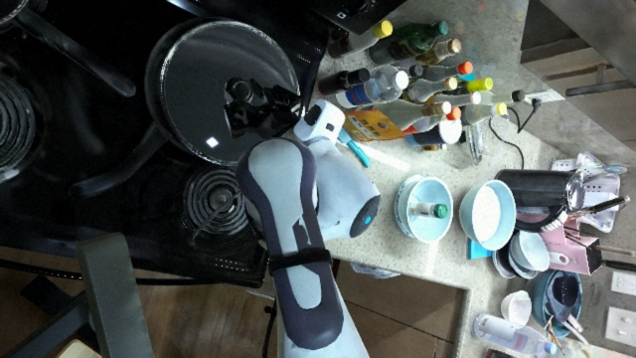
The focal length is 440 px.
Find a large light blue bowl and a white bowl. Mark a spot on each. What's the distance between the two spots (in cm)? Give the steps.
Large light blue bowl: pixel (490, 245), depth ≈ 138.2 cm
White bowl: pixel (521, 302), depth ≈ 154.1 cm
Gap in the image plane ≈ 28.4 cm
Depth gap = 154.1 - 138.2 = 15.9 cm
Distance = sqrt(gap in the image plane^2 + depth gap^2) = sqrt(28.4^2 + 15.9^2) = 32.5 cm
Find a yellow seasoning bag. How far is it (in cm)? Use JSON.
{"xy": [361, 129], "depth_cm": 112.3}
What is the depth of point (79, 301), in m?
0.530
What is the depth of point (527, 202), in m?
1.405
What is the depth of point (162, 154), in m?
0.856
